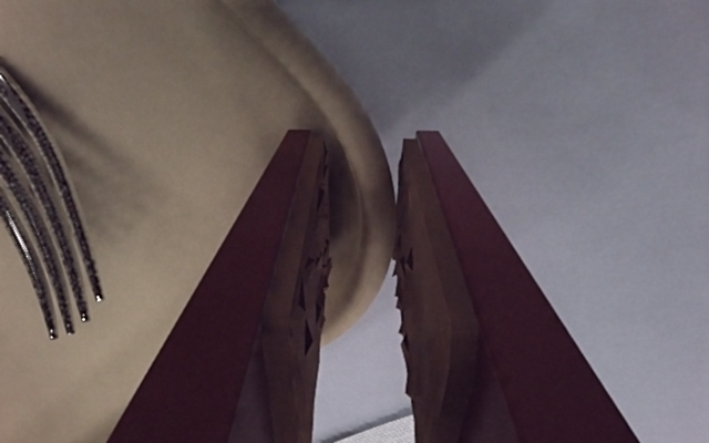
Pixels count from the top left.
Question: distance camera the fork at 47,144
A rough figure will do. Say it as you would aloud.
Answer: seven centimetres

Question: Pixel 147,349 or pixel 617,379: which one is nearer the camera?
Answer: pixel 147,349

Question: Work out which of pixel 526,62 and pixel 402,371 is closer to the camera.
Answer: pixel 526,62

